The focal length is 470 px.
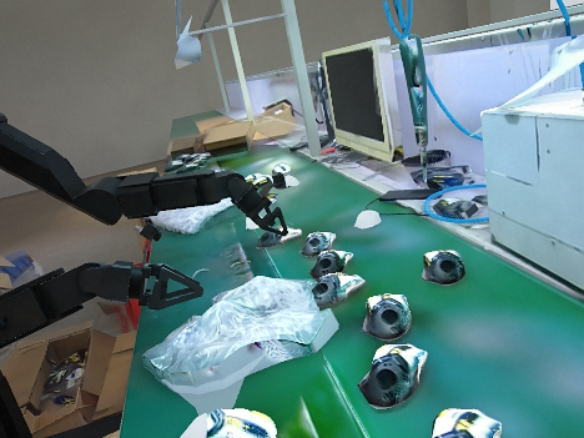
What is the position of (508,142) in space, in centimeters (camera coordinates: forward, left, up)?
(81.3, -37.0, 13.0)

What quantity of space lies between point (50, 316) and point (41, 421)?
1.15m

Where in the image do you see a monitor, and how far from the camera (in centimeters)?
(350, 104), 171.0 centimeters

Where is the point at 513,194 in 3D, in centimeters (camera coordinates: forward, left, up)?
(83.5, -38.8, 4.4)

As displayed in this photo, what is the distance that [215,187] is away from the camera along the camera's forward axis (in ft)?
3.63

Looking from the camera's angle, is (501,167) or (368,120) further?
(368,120)

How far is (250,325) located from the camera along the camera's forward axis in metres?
0.78

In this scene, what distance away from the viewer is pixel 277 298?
2.814 feet

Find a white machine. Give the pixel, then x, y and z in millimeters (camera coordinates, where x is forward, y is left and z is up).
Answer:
(575, 207), at (690, -410, 16)

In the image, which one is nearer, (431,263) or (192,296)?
(192,296)

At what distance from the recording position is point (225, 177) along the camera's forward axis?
3.646 ft

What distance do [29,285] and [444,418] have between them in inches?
25.27

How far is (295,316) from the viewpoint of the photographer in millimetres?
786

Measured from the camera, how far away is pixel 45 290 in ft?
2.45

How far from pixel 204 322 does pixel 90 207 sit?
1.627 ft

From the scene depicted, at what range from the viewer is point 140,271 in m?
0.79

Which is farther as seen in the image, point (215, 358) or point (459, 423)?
point (215, 358)

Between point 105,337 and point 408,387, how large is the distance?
5.918 ft

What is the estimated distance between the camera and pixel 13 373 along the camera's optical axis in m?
1.89
